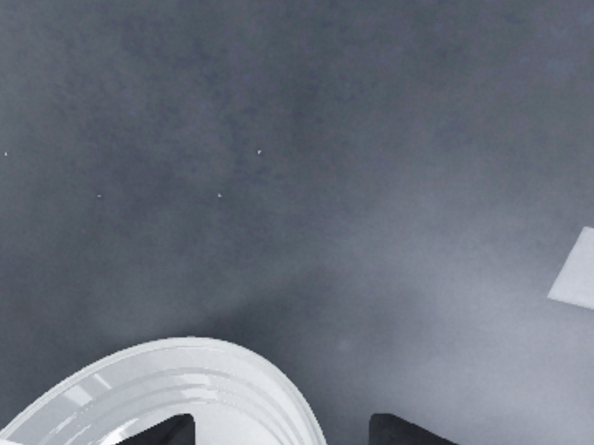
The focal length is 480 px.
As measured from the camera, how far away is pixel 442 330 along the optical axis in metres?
0.119

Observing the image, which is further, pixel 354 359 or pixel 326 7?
pixel 354 359

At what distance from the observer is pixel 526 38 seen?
9.1 centimetres

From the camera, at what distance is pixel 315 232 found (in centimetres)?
11.2

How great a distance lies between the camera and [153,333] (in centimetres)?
12.8

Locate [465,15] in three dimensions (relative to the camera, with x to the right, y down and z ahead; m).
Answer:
(0.032, -0.039, 0.091)

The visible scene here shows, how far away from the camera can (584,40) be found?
90 millimetres

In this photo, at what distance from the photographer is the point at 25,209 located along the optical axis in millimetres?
116

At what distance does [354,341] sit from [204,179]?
0.056 m

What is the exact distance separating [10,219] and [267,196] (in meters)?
0.064

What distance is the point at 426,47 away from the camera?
0.093 metres

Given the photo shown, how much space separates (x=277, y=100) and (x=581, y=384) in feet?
0.343

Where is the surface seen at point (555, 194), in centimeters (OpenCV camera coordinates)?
(5.6, -0.6, 10.3)

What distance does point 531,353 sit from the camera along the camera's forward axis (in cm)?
11.9

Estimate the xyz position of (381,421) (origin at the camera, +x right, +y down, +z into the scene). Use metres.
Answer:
(0.014, 0.033, 0.079)

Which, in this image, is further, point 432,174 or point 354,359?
point 354,359

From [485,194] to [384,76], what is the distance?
3.4 centimetres

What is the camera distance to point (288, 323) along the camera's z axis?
123mm

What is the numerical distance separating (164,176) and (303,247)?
3.6 cm

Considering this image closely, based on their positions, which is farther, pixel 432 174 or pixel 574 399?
pixel 574 399
